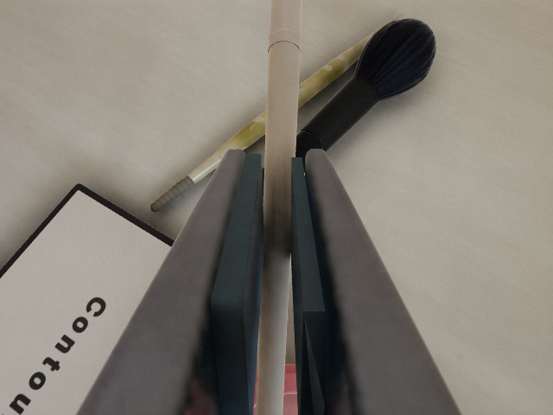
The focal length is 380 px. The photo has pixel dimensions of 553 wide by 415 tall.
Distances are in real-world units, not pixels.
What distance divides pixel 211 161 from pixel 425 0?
0.448ft

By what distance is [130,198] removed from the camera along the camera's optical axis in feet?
0.49

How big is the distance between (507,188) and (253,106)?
0.11 m

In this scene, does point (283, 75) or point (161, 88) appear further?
point (161, 88)

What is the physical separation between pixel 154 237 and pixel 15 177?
72 millimetres

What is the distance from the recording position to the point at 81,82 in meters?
0.17

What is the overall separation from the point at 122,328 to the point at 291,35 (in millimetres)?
97

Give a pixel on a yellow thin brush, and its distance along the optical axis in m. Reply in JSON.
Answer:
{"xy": [204, 169], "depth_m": 0.148}

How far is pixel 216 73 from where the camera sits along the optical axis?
0.569 ft

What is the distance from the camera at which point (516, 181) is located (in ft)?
0.49

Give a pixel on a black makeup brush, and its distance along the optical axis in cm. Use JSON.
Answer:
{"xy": [402, 40], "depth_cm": 14.4}

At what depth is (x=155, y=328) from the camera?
31 millimetres

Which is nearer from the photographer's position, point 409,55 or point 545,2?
point 409,55

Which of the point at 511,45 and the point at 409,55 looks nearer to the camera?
the point at 409,55

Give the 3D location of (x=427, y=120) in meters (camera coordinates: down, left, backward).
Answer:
(-0.037, -0.064, -0.162)

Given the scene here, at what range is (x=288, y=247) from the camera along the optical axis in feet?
0.26

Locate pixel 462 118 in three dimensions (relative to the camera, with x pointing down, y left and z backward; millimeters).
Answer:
(-38, -79, -162)

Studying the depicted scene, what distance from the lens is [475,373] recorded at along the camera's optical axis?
12.4 cm

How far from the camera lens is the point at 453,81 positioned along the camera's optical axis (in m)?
0.17
